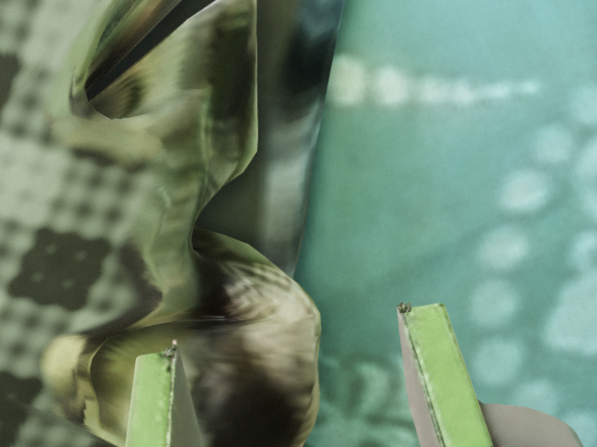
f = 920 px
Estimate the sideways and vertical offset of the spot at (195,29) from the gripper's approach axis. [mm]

19 mm left / 29 mm up

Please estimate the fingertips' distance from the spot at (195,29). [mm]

around 122 mm

